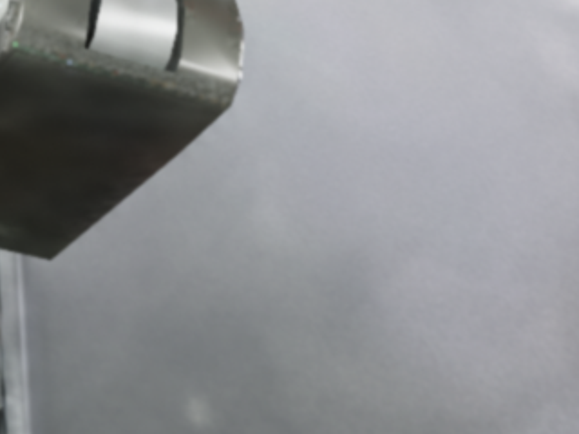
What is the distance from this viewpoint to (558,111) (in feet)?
1.475

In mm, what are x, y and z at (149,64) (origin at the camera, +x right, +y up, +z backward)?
(-15, 16, -156)

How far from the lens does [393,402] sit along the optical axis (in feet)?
1.150

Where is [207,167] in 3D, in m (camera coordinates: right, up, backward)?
(-0.022, 0.013, -0.381)

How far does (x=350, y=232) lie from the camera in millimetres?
384

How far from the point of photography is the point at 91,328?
1.087ft

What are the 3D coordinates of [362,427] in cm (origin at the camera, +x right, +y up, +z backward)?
(1.7, -4.9, -34.2)

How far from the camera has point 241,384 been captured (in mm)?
337

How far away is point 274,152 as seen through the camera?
1.291ft

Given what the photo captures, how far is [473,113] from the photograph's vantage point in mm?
435

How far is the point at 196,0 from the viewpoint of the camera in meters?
0.160

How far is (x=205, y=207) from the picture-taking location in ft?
1.216
